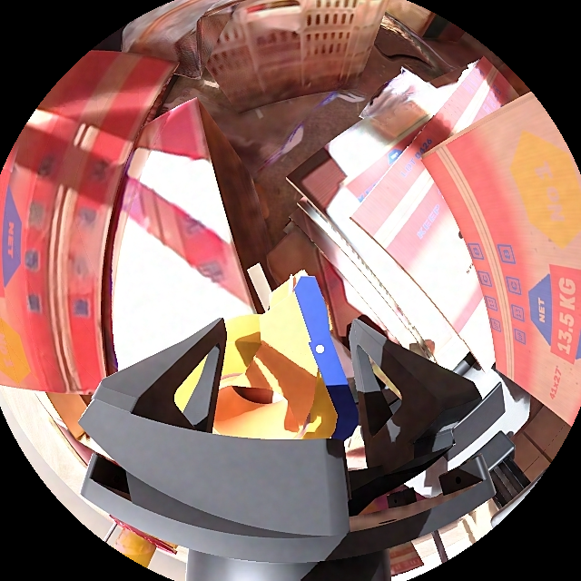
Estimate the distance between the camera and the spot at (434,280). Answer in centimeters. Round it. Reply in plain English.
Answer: The spot at (434,280) lies at roughly 24 cm from the camera.
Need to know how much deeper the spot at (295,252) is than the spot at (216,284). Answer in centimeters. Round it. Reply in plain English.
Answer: From the viewpoint, the spot at (295,252) is farther than the spot at (216,284) by approximately 15 cm.
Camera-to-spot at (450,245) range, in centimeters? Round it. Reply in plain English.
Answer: In this image, the depth of the spot at (450,245) is roughly 23 cm.
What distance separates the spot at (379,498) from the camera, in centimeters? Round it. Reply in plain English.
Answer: The spot at (379,498) has a depth from the camera of 50 cm.
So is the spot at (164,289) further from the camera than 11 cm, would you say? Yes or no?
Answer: yes
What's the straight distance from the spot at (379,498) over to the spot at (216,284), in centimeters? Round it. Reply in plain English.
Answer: The real-world distance between the spot at (379,498) and the spot at (216,284) is approximately 97 cm.
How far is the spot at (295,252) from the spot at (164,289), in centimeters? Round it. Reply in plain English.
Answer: The spot at (295,252) and the spot at (164,289) are 20 cm apart.
